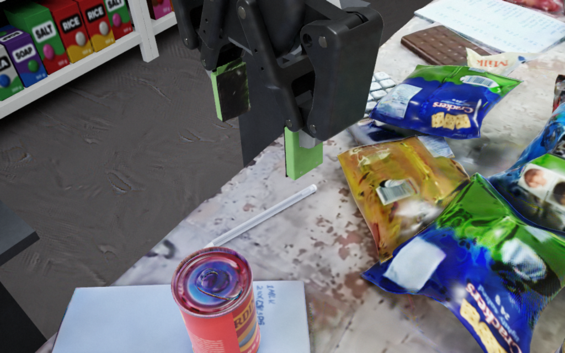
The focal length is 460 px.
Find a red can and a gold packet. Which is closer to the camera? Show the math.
Red can: at (203, 291), depth ≈ 30.7 cm
Gold packet: at (376, 174), depth ≈ 45.5 cm
Comparison: 30.7 < 45.5
Closer to the camera: red can
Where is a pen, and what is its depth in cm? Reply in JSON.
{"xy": [307, 192], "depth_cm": 48.4}
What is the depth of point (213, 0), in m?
0.227
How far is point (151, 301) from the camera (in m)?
0.396
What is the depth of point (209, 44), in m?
0.255
